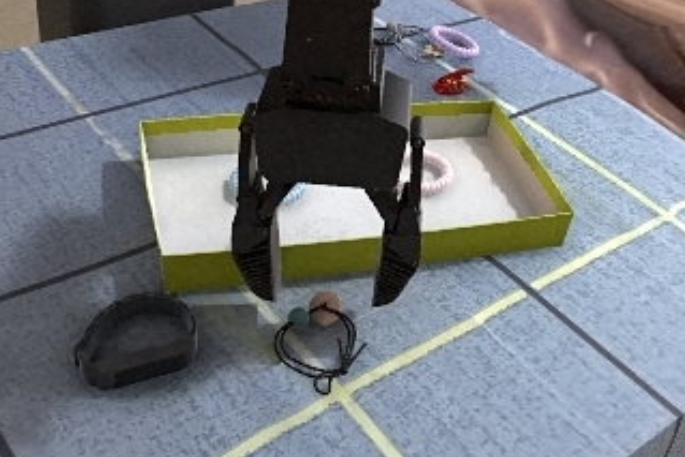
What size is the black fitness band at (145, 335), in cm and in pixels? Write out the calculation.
True span ≈ 6.8 cm
Opposite edges: (74, 356), (195, 322)
Apparent span = √((195 − 74)² + (356 − 322)²) = 126 px
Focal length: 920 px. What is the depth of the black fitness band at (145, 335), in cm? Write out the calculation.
Distance from the camera = focal length × true span ÷ apparent span = 920 × 6.8 ÷ 126 = 49.7 cm
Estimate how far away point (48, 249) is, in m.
0.594
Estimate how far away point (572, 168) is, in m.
0.773
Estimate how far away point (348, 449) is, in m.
0.500
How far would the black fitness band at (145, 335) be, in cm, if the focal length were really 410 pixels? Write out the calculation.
Distance from the camera = focal length × true span ÷ apparent span = 410 × 6.8 ÷ 126 = 22.1 cm
